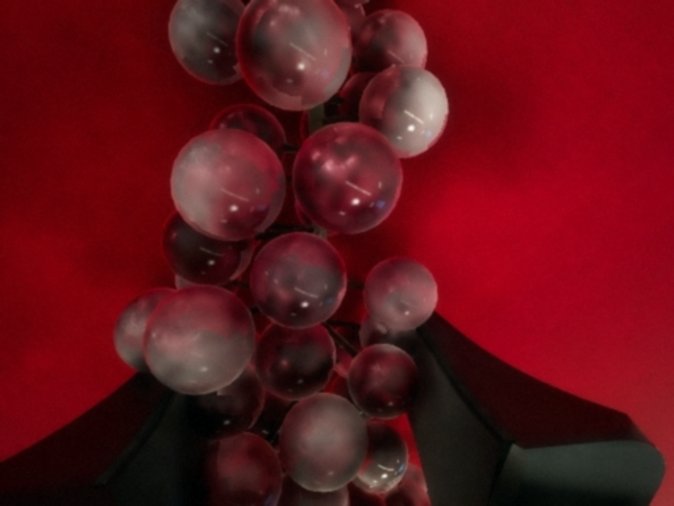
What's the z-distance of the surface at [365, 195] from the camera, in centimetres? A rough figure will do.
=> 6 centimetres
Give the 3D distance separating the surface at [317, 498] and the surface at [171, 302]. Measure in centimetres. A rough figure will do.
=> 5 centimetres
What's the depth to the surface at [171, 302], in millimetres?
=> 65 millimetres
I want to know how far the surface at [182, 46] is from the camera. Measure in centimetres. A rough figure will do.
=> 7 centimetres
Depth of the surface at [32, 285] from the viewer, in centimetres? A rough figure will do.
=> 12 centimetres
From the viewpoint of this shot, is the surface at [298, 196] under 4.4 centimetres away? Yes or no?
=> no
